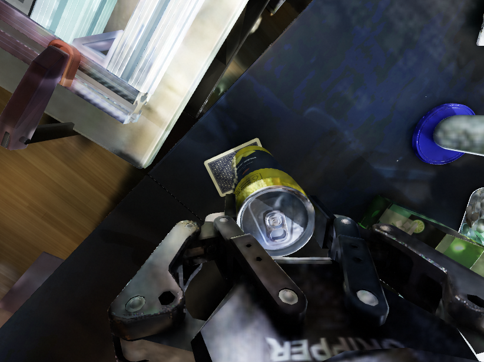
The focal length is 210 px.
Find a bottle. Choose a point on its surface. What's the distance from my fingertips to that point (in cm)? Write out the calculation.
Where the fingertips would meet: at (268, 204), depth ~ 17.0 cm
Bottle: at (475, 135), depth ~ 25.2 cm
Forward = object depth - fingertip depth = 25.2 - 17.0 = 8.2 cm
Right of the fingertips ~ 26.0 cm
Down from the fingertips ~ -6.8 cm
Straight-line distance = sqrt(forward**2 + right**2 + down**2) = sqrt(8.2**2 + 26.0**2 + (-6.8)**2) = 28.1 cm
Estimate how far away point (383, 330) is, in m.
0.064
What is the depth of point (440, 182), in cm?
33.6
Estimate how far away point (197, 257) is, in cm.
11.4
